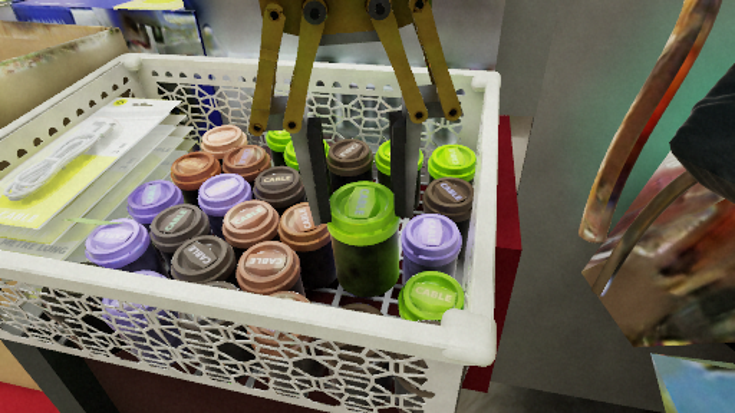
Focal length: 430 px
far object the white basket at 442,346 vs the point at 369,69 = point at 369,69
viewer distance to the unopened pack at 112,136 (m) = 0.418
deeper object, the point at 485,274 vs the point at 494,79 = point at 494,79
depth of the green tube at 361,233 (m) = 0.272
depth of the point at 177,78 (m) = 0.514
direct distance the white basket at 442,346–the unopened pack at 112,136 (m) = 0.377
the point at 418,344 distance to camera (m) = 0.213
